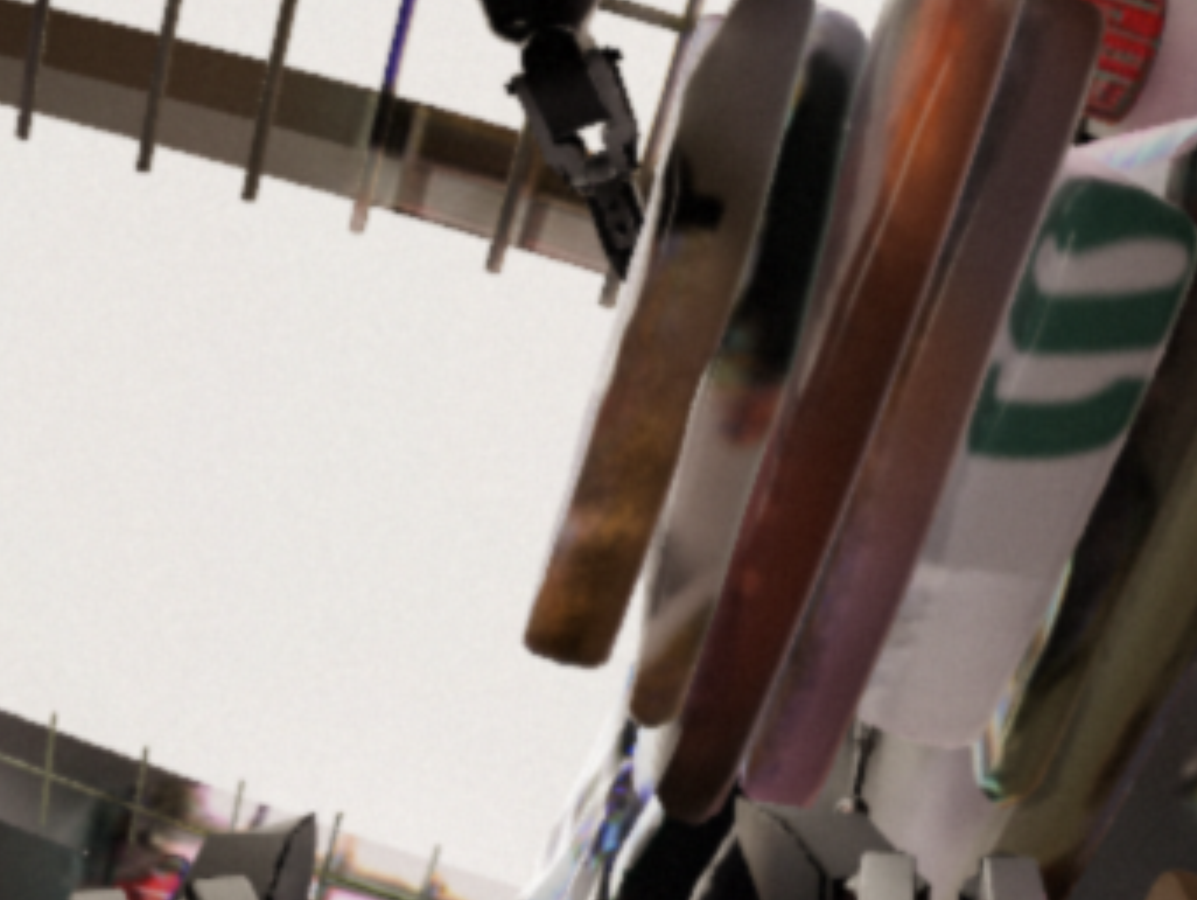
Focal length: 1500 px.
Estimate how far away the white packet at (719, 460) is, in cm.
45.9
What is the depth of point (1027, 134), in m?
0.39
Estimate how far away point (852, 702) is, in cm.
44.7
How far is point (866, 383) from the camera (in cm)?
41.3
